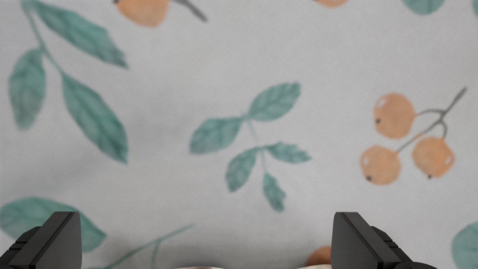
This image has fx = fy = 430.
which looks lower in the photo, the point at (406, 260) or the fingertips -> In the photo, the point at (406, 260) appears lower than the fingertips.
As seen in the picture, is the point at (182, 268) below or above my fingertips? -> In the picture, the point at (182, 268) is below the fingertips.
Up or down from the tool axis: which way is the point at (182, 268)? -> Shift down.
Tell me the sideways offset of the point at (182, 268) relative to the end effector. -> It's 1.2 centimeters to the left.
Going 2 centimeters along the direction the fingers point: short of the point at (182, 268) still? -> Yes
